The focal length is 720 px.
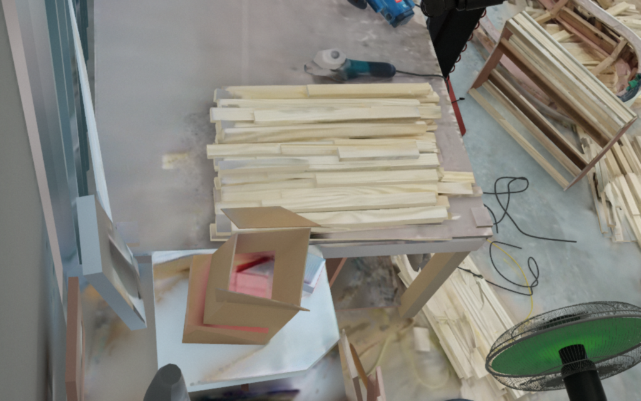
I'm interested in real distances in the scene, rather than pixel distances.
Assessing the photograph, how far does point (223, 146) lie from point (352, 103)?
0.47 m

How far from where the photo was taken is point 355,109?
7.729 ft

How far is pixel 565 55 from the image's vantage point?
10.517ft

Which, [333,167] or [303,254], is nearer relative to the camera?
[303,254]

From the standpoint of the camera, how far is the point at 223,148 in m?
2.21

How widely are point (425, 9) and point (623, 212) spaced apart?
1774 millimetres

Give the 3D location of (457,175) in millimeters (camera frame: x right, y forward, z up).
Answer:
(463, 2425, 83)

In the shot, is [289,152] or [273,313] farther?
[289,152]

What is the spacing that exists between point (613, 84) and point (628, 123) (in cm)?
98.9

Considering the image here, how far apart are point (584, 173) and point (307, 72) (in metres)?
1.68

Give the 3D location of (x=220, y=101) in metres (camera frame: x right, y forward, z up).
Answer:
(-0.321, 2.298, 0.317)

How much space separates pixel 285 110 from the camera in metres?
2.29

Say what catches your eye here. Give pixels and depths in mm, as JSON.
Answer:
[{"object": "open cardboard box", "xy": [262, 286], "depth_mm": 1954}, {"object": "pale slat", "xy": [292, 118], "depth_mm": 2278}]

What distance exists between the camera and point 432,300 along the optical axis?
2.98m

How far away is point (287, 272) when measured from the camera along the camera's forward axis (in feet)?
6.51

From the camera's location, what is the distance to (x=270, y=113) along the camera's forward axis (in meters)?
2.27

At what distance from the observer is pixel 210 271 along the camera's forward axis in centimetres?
192.9

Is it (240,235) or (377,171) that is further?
(377,171)
